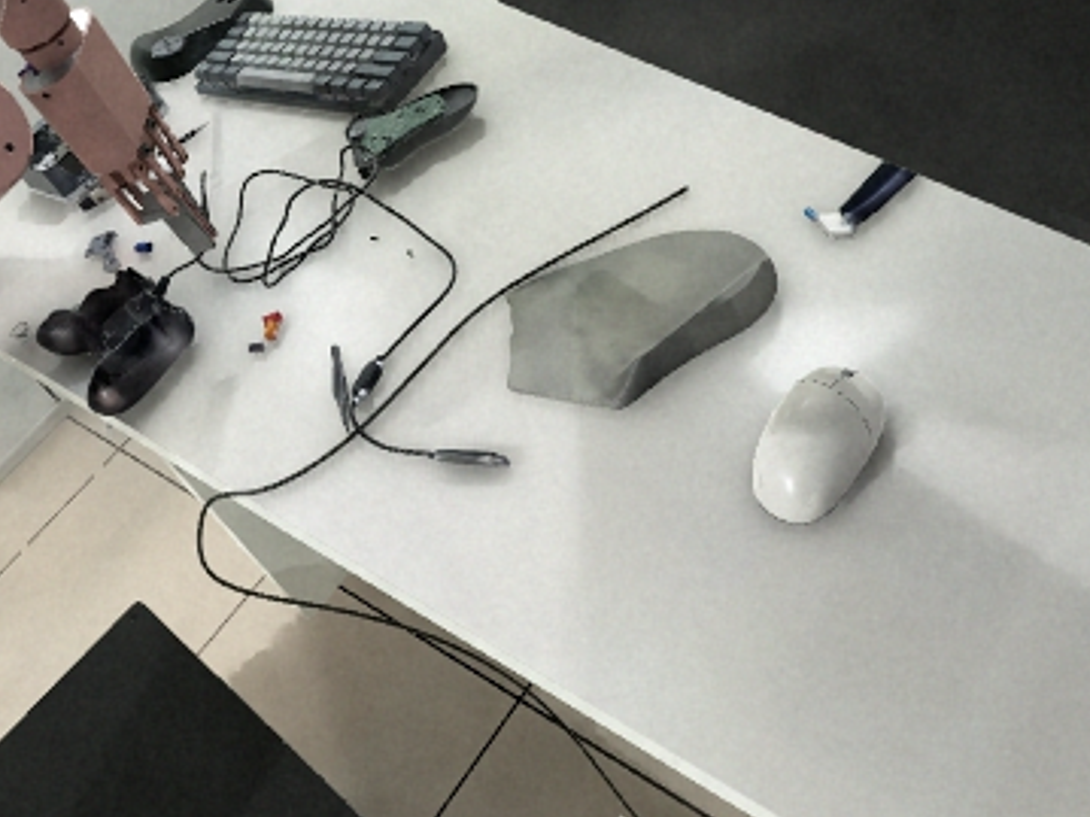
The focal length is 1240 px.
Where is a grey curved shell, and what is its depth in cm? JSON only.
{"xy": [593, 350], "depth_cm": 85.0}
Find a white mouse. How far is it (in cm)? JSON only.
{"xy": [827, 447], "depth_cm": 69.1}
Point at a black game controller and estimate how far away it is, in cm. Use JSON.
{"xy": [159, 335], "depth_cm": 101.0}
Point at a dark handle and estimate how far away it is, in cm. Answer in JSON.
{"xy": [845, 229], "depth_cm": 83.9}
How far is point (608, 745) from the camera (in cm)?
147.9
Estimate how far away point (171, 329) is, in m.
1.013
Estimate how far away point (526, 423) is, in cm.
83.2
